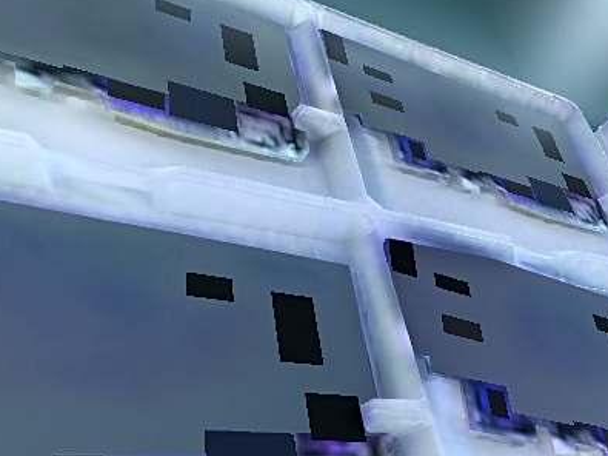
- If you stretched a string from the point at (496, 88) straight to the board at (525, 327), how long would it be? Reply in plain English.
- The actual distance between the point at (496, 88) and the board at (525, 327) is close to 105 millimetres.
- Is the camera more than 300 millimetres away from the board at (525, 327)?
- Nope
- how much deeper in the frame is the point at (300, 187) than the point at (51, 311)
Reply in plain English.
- The distance from the camera to the point at (300, 187) exceeds that to the point at (51, 311) by 49 millimetres.
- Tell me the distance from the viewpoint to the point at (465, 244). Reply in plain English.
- The depth of the point at (465, 244) is 161 millimetres.
